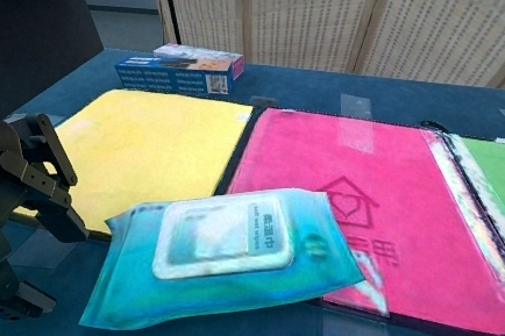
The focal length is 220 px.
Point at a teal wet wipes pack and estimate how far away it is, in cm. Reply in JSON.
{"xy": [178, 247], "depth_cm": 16.6}
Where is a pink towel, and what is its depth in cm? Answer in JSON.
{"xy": [384, 220], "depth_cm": 23.9}
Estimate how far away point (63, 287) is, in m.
0.19
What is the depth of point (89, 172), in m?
0.28
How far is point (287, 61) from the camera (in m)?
0.95
